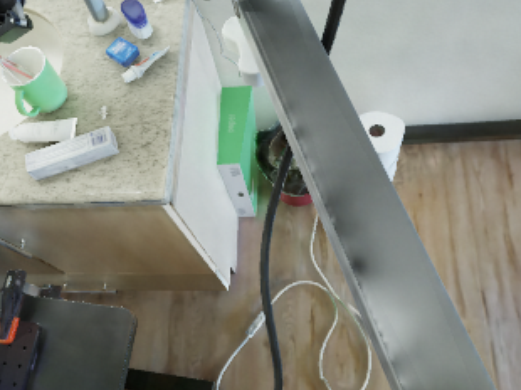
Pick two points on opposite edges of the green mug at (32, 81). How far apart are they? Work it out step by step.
Real size ≈ 7.1 cm
Endpoints: (15, 90), (55, 70)
Size in the image = √((55 − 15)² + (90 − 70)²) = 45 px
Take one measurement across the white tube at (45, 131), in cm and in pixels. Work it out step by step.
Real size ≈ 9.6 cm
Endpoints: (17, 135), (75, 128)
Size in the image = √((75 − 17)² + (135 − 128)²) = 58 px
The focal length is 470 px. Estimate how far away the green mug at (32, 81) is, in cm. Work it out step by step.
Distance = focal length × real size / size in the image = 470 × 7.1 / 45 = 74.2 cm
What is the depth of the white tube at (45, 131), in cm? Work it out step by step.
Distance = focal length × real size / size in the image = 470 × 9.6 / 58 = 77.8 cm
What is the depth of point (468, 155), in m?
1.56
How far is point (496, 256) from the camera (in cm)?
142.3
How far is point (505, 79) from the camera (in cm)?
130.2
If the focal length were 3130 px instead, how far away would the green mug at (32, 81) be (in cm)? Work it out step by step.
Distance = focal length × real size / size in the image = 3130 × 7.1 / 45 = 493.8 cm
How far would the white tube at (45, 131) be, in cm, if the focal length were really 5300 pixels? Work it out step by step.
Distance = focal length × real size / size in the image = 5300 × 9.6 / 58 = 877.2 cm
